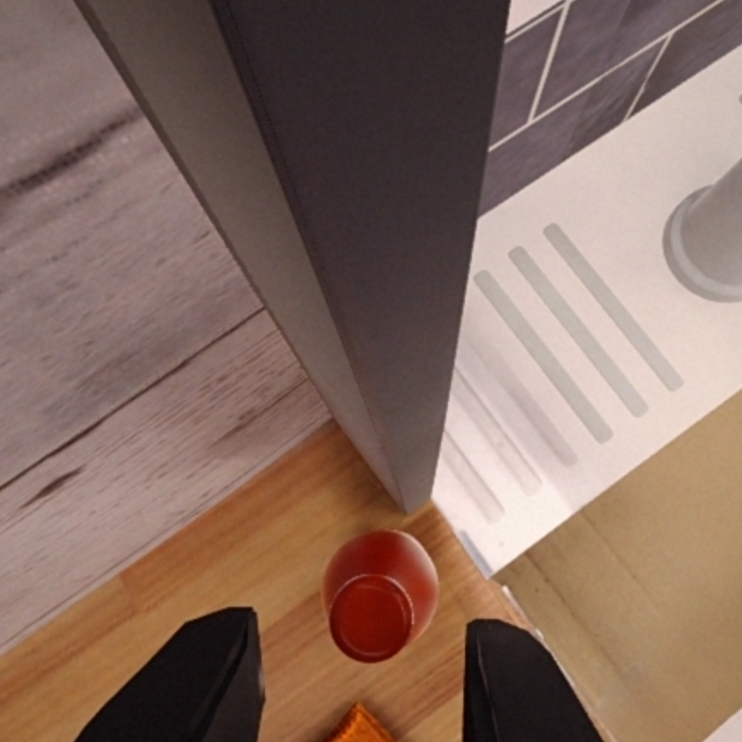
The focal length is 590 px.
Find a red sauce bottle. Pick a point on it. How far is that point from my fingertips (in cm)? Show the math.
Where the fingertips would meet: at (361, 656), depth ~ 11.8 cm
Red sauce bottle: at (366, 609), depth ~ 11.2 cm
Forward = object depth - fingertip depth = 11.2 - 11.8 = -0.6 cm
Right of the fingertips ~ 0.2 cm
Down from the fingertips ~ -1.1 cm
Straight-line distance = sqrt(forward**2 + right**2 + down**2) = sqrt((-0.6)**2 + 0.2**2 + (-1.1)**2) = 1.3 cm
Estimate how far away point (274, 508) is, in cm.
22.5
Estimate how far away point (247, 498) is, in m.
0.23
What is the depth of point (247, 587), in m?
0.22
